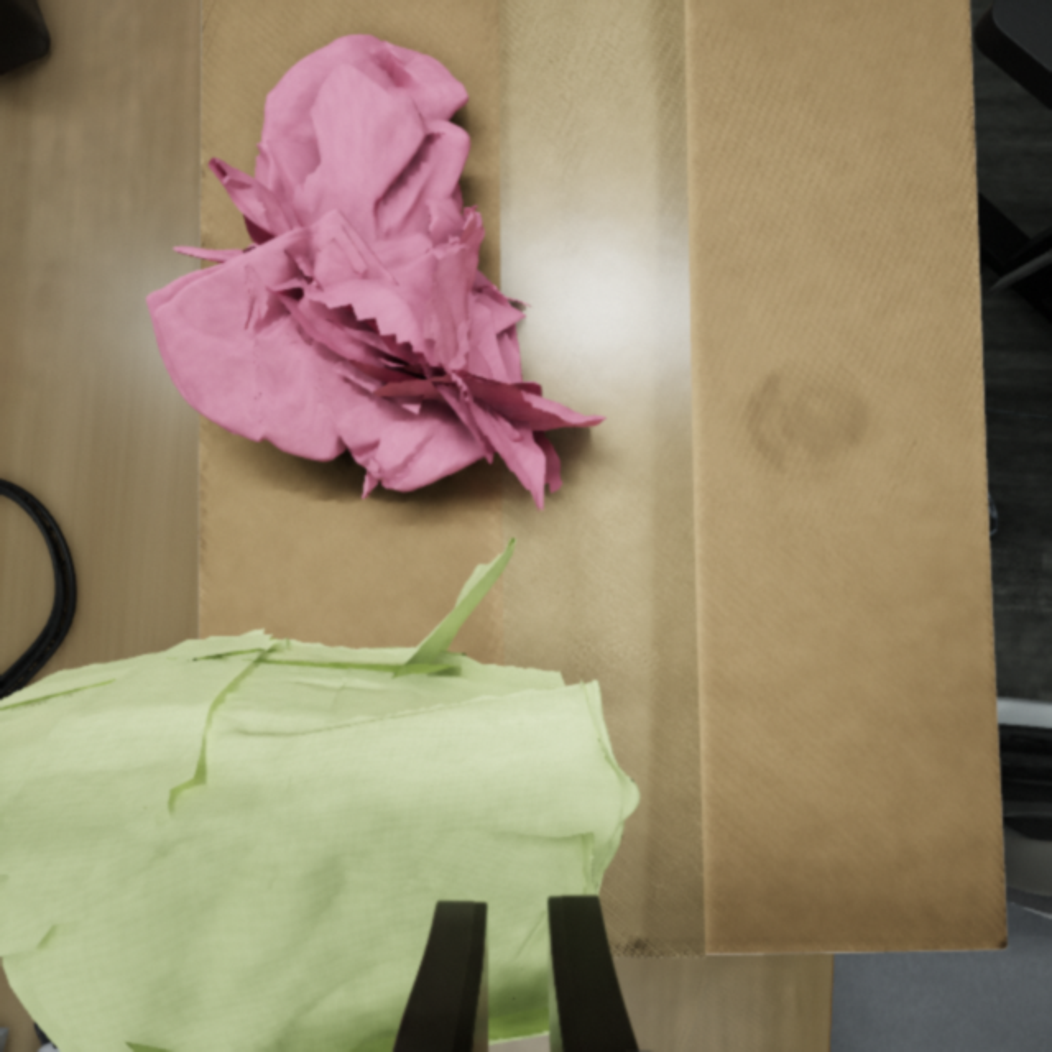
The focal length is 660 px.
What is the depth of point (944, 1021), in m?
0.687
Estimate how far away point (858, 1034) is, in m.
0.680
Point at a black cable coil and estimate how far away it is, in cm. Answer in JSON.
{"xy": [30, 656], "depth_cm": 57.6}
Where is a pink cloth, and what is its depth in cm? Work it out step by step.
Pixel: (316, 373)
Opposite edges: (264, 109), (425, 486)
Apparent size = sqrt((425 - 264)**2 + (486 - 109)**2) = 410 px
Real size ~ 17.2 cm
Distance from the camera = focal length * real size / apparent size = 660 * 17.2 / 410 = 27.7 cm
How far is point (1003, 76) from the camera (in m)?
1.260
